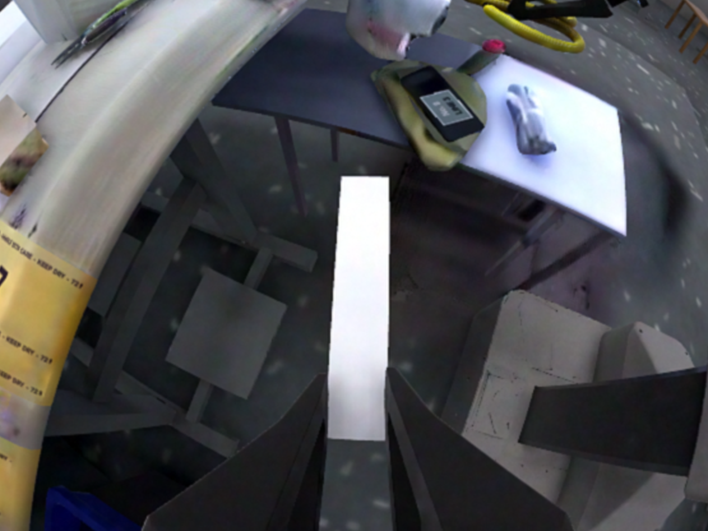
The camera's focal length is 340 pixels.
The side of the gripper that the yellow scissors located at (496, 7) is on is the right.
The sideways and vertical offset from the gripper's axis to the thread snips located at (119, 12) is 20.1 centimeters to the left and 20.1 centimeters up.
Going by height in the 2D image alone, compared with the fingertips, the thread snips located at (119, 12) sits higher.
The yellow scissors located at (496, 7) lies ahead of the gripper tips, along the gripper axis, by 18.4 centimeters.
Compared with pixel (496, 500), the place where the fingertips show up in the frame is higher.
